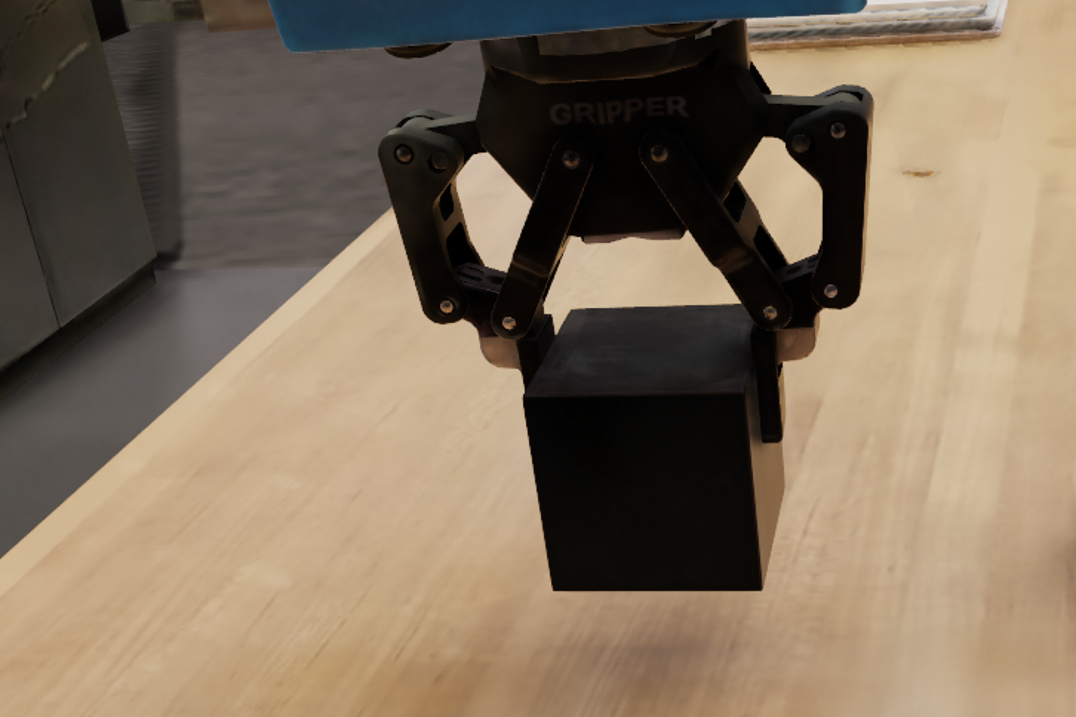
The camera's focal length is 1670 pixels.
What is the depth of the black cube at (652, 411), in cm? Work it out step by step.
True span ≈ 9.1 cm
Endpoints: (649, 306), (658, 591)
Apparent span = √((658 - 649)² + (591 - 306)²) = 285 px
Depth = focal length × true span / apparent span = 1670 × 9.1 / 285 = 53.3 cm
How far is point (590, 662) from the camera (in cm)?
55.3
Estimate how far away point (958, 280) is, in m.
0.816
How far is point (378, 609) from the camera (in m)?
0.596
